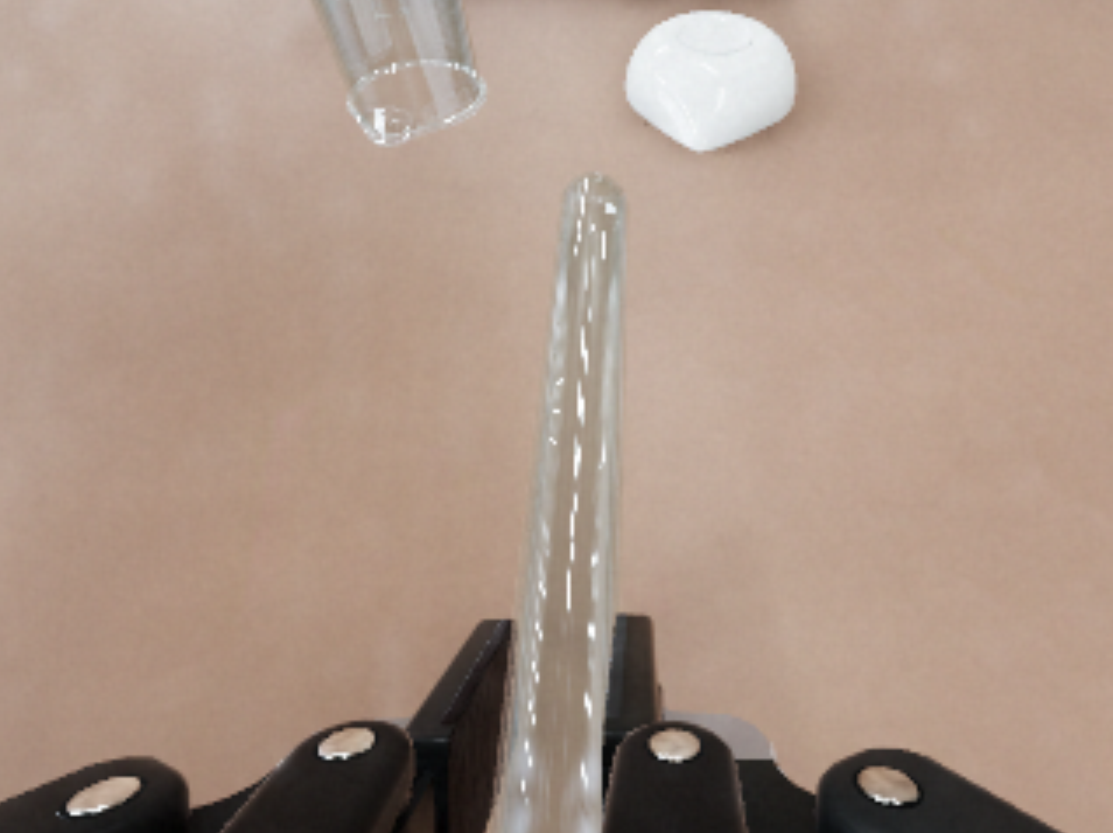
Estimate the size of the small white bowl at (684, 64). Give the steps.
Physical size ~ 6.3 cm
Edge pixels: (626, 80), (793, 80)
Size in the image = 793 - 626 = 167 px
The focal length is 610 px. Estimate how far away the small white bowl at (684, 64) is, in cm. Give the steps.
Depth = focal length * physical size / size in the image = 610 * 6.3 / 167 = 23.0 cm
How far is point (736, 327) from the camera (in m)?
0.183
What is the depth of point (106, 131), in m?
0.235
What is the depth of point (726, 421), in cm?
16.5
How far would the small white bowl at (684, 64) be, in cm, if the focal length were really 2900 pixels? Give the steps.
Depth = focal length * physical size / size in the image = 2900 * 6.3 / 167 = 109.4 cm
